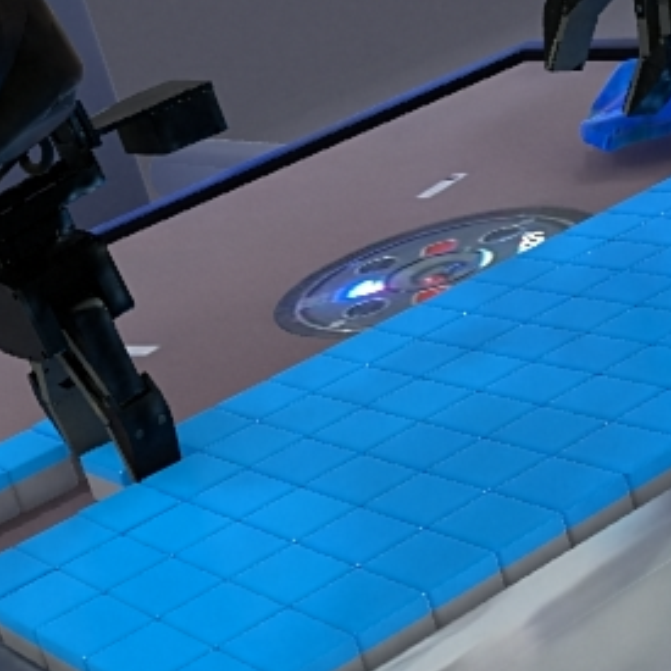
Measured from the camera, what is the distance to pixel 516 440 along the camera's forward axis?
2.981 feet

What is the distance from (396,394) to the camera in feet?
3.325

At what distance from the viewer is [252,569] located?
85.8 cm

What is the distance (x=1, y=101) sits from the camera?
86.2cm

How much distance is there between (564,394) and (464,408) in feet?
0.170

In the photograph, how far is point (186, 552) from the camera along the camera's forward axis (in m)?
0.898

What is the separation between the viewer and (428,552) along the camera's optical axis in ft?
2.696

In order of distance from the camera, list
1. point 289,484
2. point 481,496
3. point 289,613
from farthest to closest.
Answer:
point 289,484 > point 481,496 > point 289,613

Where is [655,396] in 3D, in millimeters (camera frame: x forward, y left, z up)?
(911, -150, -29)

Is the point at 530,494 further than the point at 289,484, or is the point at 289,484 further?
the point at 289,484

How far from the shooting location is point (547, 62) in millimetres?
1233

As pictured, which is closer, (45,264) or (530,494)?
(530,494)

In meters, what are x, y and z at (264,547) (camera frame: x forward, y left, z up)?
(0.877, 0.032, -0.095)

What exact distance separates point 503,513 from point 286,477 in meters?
0.149

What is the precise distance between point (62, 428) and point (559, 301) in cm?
28.1

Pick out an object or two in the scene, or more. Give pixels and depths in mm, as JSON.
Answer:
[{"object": "blue tile", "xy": [93, 618], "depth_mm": 859}]

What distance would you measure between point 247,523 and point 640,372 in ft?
0.667

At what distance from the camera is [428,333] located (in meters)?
1.092
